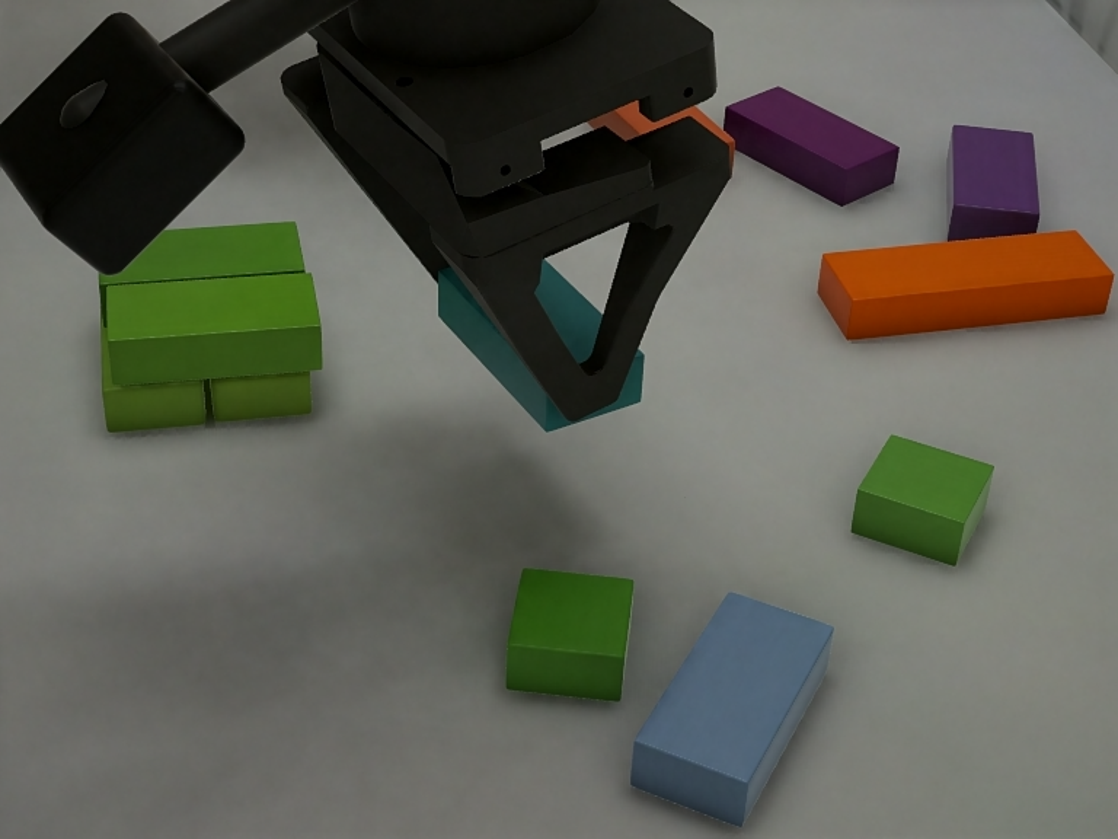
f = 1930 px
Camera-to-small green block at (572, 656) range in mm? 451 millimetres
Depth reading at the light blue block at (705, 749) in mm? 426 millimetres
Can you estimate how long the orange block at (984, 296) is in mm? 91 millimetres
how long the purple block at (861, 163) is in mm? 64 millimetres
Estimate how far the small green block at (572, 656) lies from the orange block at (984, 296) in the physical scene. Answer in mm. 210 millimetres
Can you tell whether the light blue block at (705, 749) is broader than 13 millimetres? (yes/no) yes
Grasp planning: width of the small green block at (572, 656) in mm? 28 millimetres
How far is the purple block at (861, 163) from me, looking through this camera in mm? 650 millimetres
